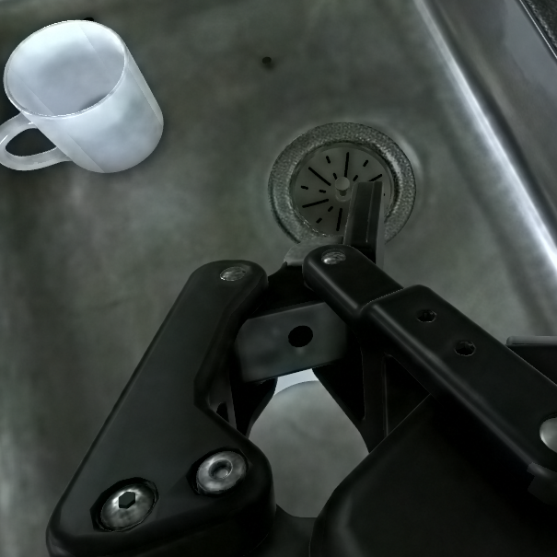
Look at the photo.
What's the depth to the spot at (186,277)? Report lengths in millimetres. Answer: 449 millimeters
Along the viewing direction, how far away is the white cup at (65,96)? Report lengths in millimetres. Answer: 472 millimeters
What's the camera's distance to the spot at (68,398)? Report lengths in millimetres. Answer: 434 millimeters
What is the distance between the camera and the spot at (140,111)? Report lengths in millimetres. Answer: 432 millimeters
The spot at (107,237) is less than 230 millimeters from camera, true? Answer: no
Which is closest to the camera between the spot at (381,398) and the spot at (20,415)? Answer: the spot at (381,398)
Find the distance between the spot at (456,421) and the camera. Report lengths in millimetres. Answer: 82 millimeters
